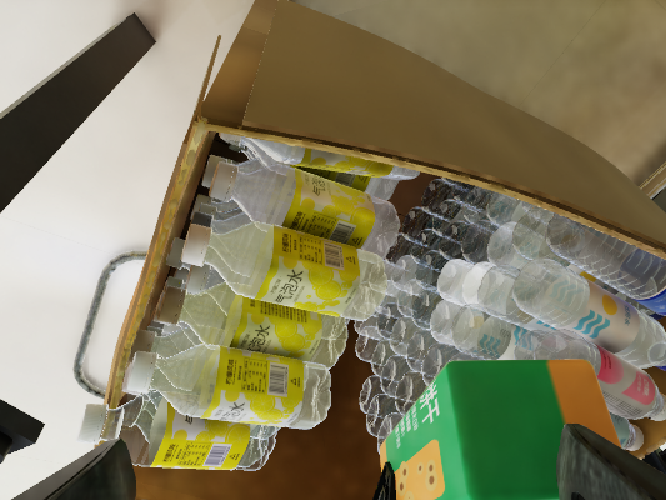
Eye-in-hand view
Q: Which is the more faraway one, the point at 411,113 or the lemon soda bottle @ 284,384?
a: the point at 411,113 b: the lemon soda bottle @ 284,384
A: b: the lemon soda bottle @ 284,384
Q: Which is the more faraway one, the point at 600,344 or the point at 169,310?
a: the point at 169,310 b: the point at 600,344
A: b: the point at 600,344
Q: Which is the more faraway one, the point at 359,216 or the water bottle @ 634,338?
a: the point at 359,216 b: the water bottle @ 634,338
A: b: the water bottle @ 634,338
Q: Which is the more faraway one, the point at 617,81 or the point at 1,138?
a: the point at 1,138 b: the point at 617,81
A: b: the point at 617,81
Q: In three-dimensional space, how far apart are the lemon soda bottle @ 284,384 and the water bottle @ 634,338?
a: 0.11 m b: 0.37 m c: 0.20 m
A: b: 0.37 m
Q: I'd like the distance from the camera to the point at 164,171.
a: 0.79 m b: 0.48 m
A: a: 0.79 m
